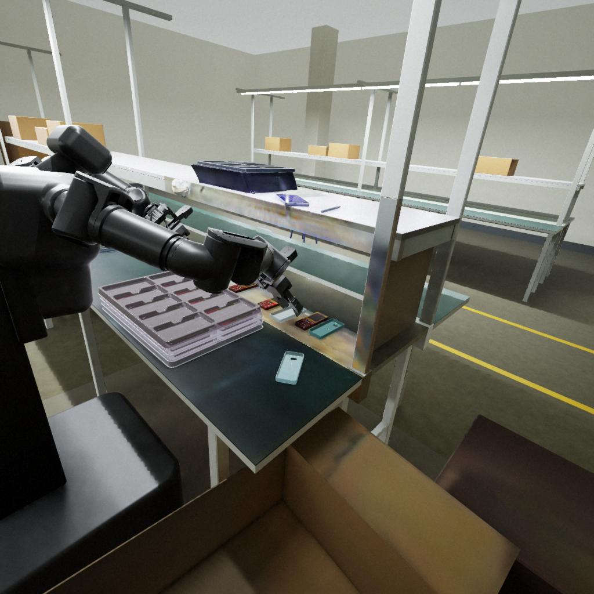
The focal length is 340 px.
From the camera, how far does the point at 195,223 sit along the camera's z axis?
250.5 centimetres

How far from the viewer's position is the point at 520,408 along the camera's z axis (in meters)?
2.033

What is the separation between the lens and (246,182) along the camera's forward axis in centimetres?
124.4

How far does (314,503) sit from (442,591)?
0.332 m

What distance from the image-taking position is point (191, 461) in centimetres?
154.8

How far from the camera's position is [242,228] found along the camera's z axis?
2.462m

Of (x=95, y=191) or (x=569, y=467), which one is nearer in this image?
(x=95, y=191)

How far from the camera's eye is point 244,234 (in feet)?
7.610

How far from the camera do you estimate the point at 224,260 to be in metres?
0.691

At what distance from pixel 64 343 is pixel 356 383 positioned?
2.215 meters

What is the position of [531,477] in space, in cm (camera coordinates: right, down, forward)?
(61.6, 47.6, 88.9)

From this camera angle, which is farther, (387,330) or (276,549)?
(387,330)

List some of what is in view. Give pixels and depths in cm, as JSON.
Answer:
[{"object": "plastic tray", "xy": [145, 300], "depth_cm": 117.3}, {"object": "teal phone case", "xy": [317, 332], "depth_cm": 117.9}]

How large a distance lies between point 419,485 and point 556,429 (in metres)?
1.632

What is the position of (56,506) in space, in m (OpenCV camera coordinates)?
(-0.724, 0.629, 1.017)

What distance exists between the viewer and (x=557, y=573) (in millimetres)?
686

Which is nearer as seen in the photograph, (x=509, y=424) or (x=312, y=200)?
(x=312, y=200)

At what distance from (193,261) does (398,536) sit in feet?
2.281
